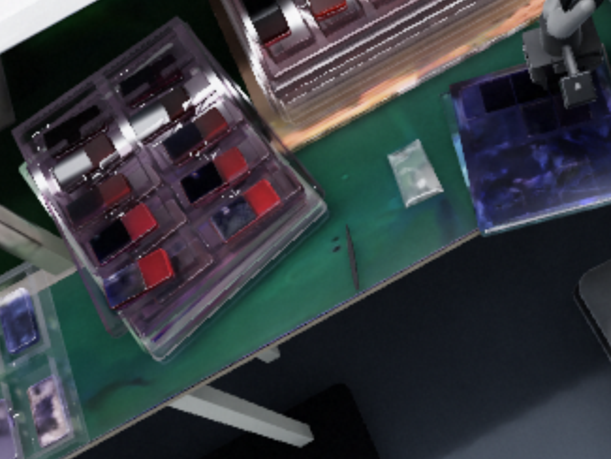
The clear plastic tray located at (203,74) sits 48.7 in from the camera.
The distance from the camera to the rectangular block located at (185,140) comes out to 47.2 in.
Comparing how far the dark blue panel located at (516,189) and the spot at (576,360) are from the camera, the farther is the spot at (576,360).
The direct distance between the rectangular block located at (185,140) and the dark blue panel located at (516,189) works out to 20.4 in.
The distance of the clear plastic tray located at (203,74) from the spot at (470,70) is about 17.0 in.
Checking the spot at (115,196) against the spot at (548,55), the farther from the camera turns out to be the spot at (115,196).
